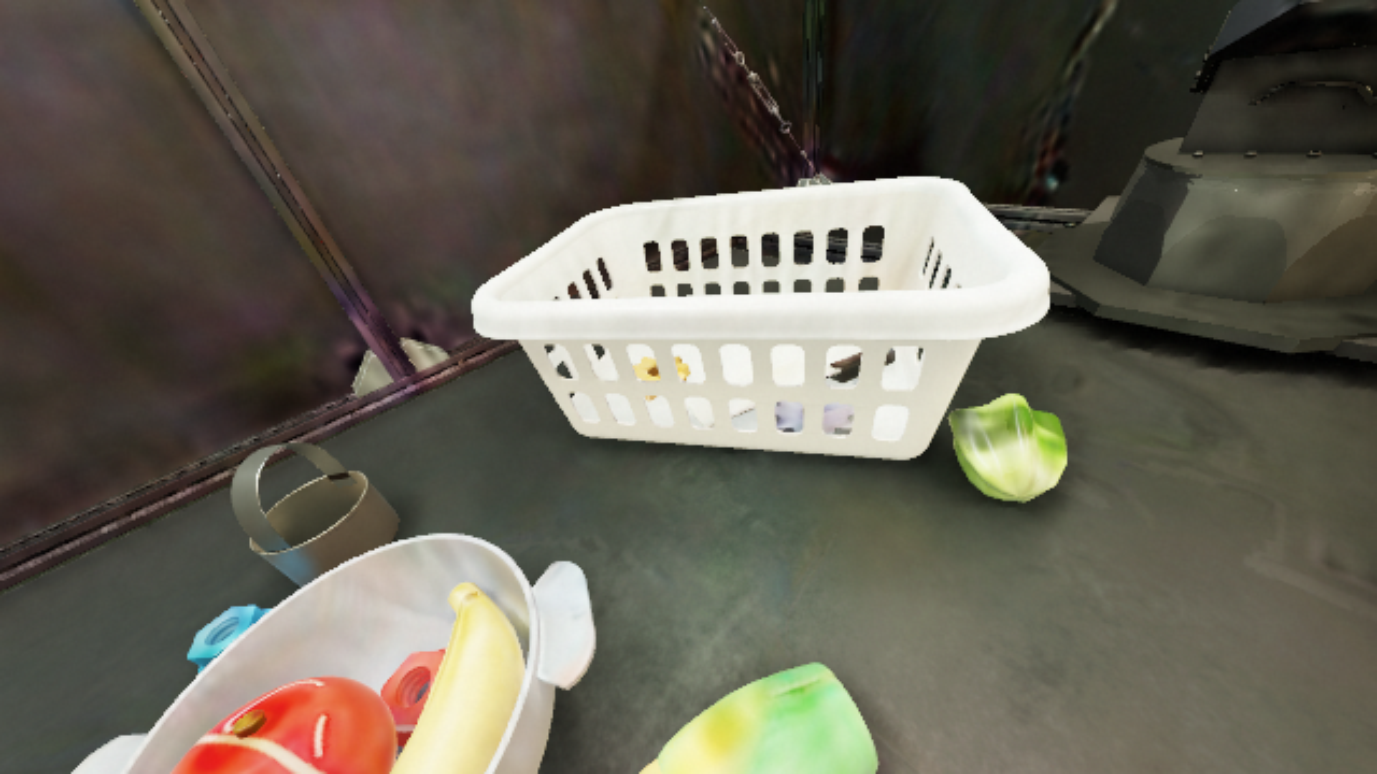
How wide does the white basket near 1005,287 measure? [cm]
23.6
